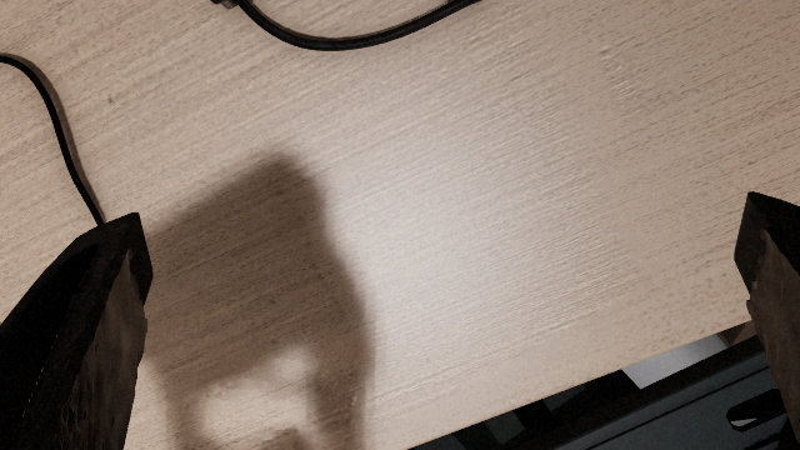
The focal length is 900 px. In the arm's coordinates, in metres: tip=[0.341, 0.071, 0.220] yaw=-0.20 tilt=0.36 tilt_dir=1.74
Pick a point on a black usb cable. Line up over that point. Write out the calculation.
Black usb cable: pixel (49, 100)
Spot straight below the gripper: (494, 35)
Offset right in the image ≈ -0.192 m
Offset up in the image ≈ -0.023 m
Image right, in the arm's axes = (cos(yaw), sin(yaw)) = (cos(-0.20), sin(-0.20)) = (0.980, -0.199)
Image up, in the arm's axes = (-sin(yaw), cos(yaw)) = (0.199, 0.980)
Move = offset right × image right + offset up × image up = -0.192 × (0.980, -0.199) + (-0.023) × (0.199, 0.980) = (-0.193, 0.016) m
Goal = tip + move = (0.341, 0.071) + (-0.193, 0.016) = (0.148, 0.087) m
Distance to move = √((-0.193)² + 0.016²) = 0.194 m
Lined up already (within 0.02 m)? 0.194 ≥ 0.02, so no
